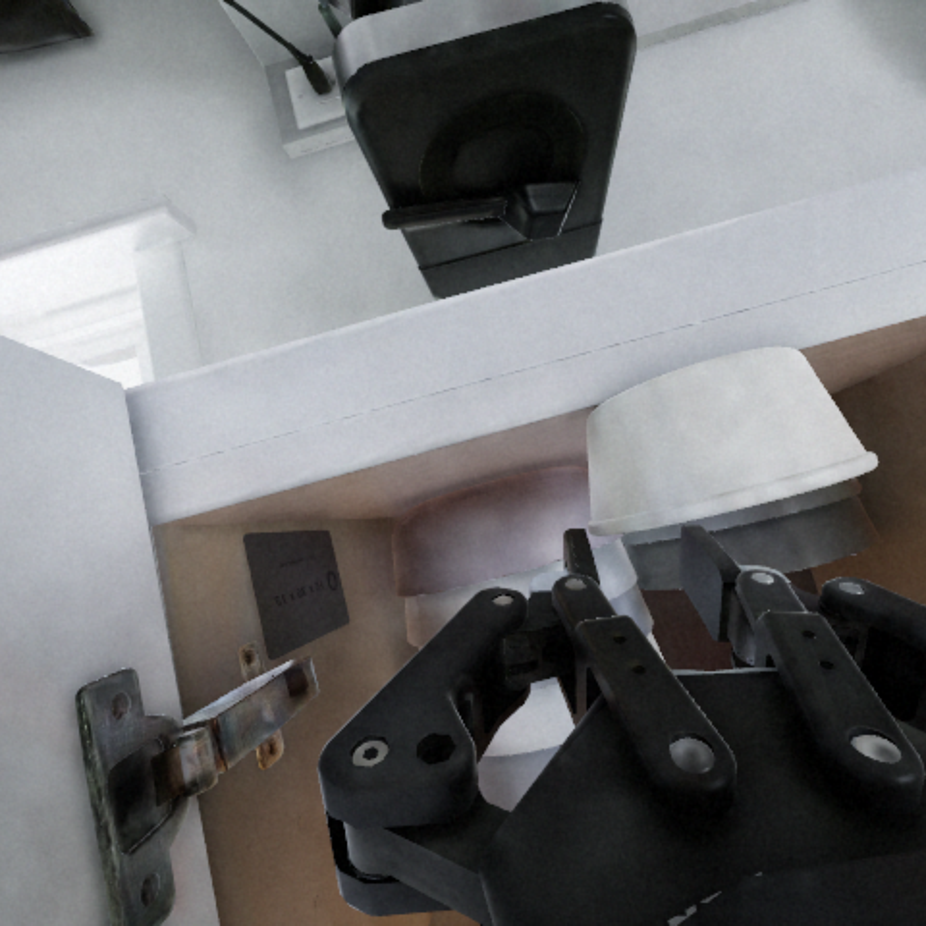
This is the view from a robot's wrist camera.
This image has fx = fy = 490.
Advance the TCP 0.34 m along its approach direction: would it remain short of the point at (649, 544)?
No.
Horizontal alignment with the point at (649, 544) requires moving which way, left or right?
Right.
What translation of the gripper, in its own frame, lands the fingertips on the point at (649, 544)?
Right 0.050 m, down 0.068 m, forward 0.158 m.
